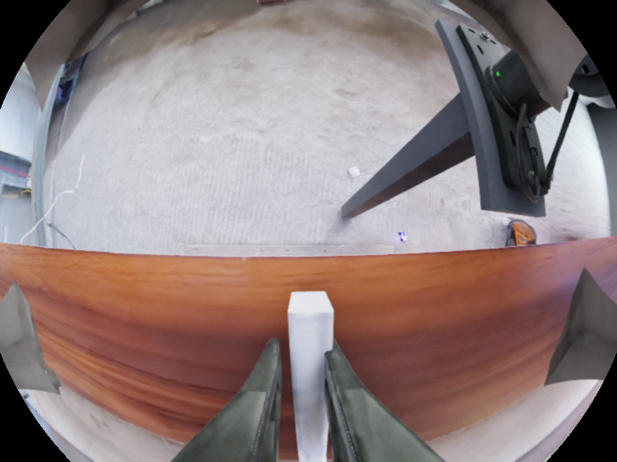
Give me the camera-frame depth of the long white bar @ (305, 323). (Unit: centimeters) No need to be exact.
8
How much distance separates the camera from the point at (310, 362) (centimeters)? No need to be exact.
8
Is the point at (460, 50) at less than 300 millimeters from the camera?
Yes.
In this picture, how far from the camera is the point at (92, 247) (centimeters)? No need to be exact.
98
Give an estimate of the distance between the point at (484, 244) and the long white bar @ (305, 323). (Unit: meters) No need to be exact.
1.39
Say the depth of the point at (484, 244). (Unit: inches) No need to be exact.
41
